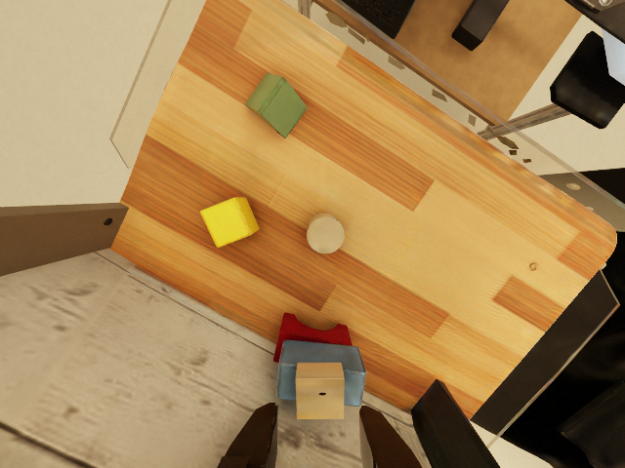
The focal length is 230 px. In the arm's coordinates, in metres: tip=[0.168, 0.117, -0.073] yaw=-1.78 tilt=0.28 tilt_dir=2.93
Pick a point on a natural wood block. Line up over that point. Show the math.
Natural wood block: pixel (313, 402)
Where the gripper would land: (317, 392)
Error right in the picture ≈ -0.003 m
Error up in the picture ≈ -0.007 m
Picture right, in the arm's axes = (cos(yaw), sin(yaw)) = (cos(-1.78), sin(-1.78)) = (-0.208, -0.978)
Picture up, in the arm's axes = (-sin(yaw), cos(yaw)) = (0.978, -0.208)
Move = error right × picture right + error up × picture up = -0.003 × (-0.208, -0.978) + (-0.007) × (0.978, -0.208) = (-0.006, 0.004) m
Goal = tip + move = (0.168, 0.117) + (-0.006, 0.004) = (0.162, 0.121) m
Distance to move = √((-0.006)² + 0.004²) = 0.007 m
Lined up to begin with (within 0.02 m)? 0.007 < 0.02, so yes
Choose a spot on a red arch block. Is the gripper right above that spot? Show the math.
Red arch block: pixel (292, 331)
Where the gripper would land: (317, 392)
Error right in the picture ≈ -0.020 m
Error up in the picture ≈ 0.011 m
Picture right, in the arm's axes = (cos(yaw), sin(yaw)) = (cos(-1.78), sin(-1.78)) = (-0.208, -0.978)
Picture up, in the arm's axes = (-sin(yaw), cos(yaw)) = (0.978, -0.208)
Move = error right × picture right + error up × picture up = -0.020 × (-0.208, -0.978) + 0.011 × (0.978, -0.208) = (0.015, 0.017) m
Goal = tip + move = (0.168, 0.117) + (0.015, 0.017) = (0.183, 0.134) m
Distance to move = √(0.015² + 0.017²) = 0.023 m
Lined up (within 0.02 m)? 0.023 ≥ 0.02, so no
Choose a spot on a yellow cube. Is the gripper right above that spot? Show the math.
Yellow cube: pixel (238, 216)
Where the gripper would land: (317, 392)
Error right in the picture ≈ -0.056 m
Error up in the picture ≈ 0.104 m
Picture right, in the arm's axes = (cos(yaw), sin(yaw)) = (cos(-1.78), sin(-1.78)) = (-0.208, -0.978)
Picture up, in the arm's axes = (-sin(yaw), cos(yaw)) = (0.978, -0.208)
Move = error right × picture right + error up × picture up = -0.056 × (-0.208, -0.978) + 0.104 × (0.978, -0.208) = (0.113, 0.033) m
Goal = tip + move = (0.168, 0.117) + (0.113, 0.033) = (0.281, 0.150) m
Distance to move = √(0.113² + 0.033²) = 0.118 m
Lined up (within 0.02 m)? 0.118 ≥ 0.02, so no
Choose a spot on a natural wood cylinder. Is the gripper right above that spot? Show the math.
Natural wood cylinder: pixel (322, 239)
Where the gripper would land: (317, 392)
Error right in the picture ≈ 0.004 m
Error up in the picture ≈ 0.087 m
Picture right, in the arm's axes = (cos(yaw), sin(yaw)) = (cos(-1.78), sin(-1.78)) = (-0.208, -0.978)
Picture up, in the arm's axes = (-sin(yaw), cos(yaw)) = (0.978, -0.208)
Move = error right × picture right + error up × picture up = 0.004 × (-0.208, -0.978) + 0.087 × (0.978, -0.208) = (0.084, -0.022) m
Goal = tip + move = (0.168, 0.117) + (0.084, -0.022) = (0.252, 0.095) m
Distance to move = √(0.084² + (-0.022)²) = 0.087 m
Lined up (within 0.02 m)? 0.087 ≥ 0.02, so no
